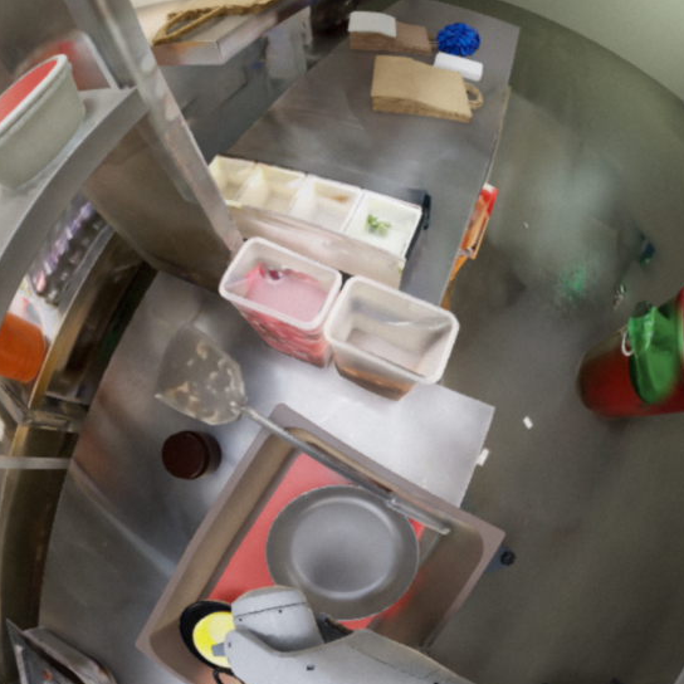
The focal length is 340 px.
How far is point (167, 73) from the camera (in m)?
1.02
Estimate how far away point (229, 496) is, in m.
0.41
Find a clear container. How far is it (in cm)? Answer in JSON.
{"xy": [405, 345], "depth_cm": 55.4}
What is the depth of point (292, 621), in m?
0.22
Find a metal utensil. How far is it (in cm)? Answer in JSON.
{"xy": [206, 366], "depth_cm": 39.2}
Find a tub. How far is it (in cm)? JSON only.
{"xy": [43, 120], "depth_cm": 11.2}
